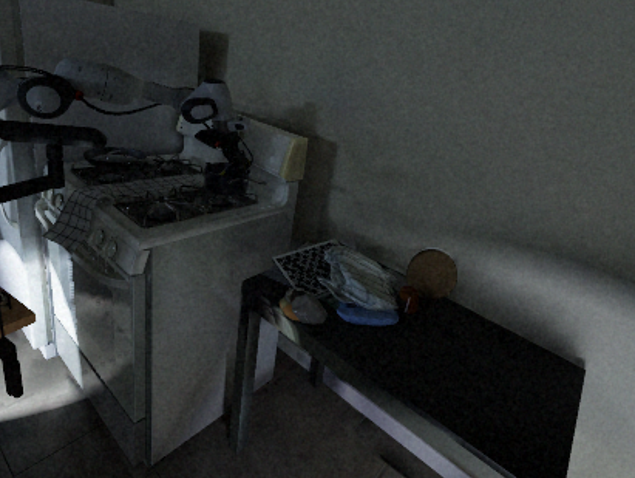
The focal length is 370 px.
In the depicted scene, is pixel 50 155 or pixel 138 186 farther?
pixel 138 186

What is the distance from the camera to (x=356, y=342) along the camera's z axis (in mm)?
1113

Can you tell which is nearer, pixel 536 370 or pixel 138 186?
pixel 536 370

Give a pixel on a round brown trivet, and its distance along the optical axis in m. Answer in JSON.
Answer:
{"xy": [434, 280], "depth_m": 1.329}

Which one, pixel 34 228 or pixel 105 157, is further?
pixel 34 228

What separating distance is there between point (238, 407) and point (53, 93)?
1.198m

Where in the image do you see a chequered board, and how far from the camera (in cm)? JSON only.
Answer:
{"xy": [311, 266], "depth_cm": 136.6}

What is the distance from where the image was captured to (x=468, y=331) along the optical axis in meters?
1.209

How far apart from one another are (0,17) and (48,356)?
1.432 metres

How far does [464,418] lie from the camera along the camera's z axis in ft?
3.021

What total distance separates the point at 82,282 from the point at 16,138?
87.2 cm

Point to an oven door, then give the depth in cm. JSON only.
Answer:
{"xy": [107, 336], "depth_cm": 142.9}

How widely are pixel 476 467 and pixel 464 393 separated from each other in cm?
16.2

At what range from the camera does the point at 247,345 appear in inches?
55.25

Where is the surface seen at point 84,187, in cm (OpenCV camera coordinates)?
(-79.2, -18.7, 138.4)

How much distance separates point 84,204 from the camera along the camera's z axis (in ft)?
4.307

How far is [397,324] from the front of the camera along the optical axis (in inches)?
47.46

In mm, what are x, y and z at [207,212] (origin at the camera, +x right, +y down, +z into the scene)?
(-372, -100, 1367)

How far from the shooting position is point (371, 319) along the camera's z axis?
1182 mm

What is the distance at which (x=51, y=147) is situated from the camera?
0.755m
